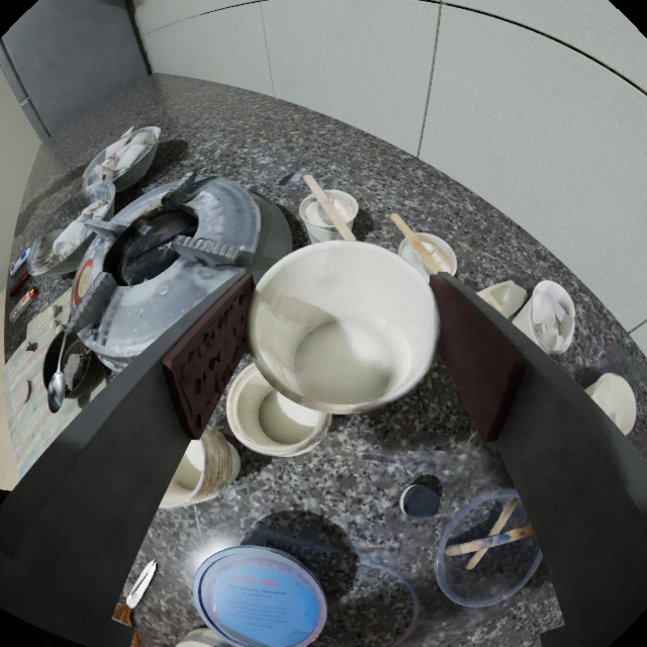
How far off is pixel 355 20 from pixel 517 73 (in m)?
0.241

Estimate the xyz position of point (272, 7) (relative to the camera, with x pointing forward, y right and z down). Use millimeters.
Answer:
(315, -94, -579)

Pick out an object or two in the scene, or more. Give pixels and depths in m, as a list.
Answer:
- paper cup [363, 349]: 0.123 m
- orange handled scissors [134, 593]: 0.147 m

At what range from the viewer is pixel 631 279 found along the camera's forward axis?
0.206 m

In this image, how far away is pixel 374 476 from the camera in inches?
8.05

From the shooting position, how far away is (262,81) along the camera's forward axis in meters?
0.510

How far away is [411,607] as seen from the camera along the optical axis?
150mm

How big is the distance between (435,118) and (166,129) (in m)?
0.565

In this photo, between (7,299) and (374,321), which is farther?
(7,299)

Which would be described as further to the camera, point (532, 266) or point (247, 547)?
point (532, 266)

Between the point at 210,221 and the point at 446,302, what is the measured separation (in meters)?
0.226

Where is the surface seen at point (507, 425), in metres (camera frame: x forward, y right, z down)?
(0.046, 0.035, 0.019)

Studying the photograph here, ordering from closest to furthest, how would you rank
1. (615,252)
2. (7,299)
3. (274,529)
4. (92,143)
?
1. (274,529)
2. (615,252)
3. (7,299)
4. (92,143)

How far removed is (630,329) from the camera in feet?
0.760

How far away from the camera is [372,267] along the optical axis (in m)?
0.101

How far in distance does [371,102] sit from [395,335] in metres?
0.430

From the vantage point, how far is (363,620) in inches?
5.79

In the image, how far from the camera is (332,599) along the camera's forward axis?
15.8 cm
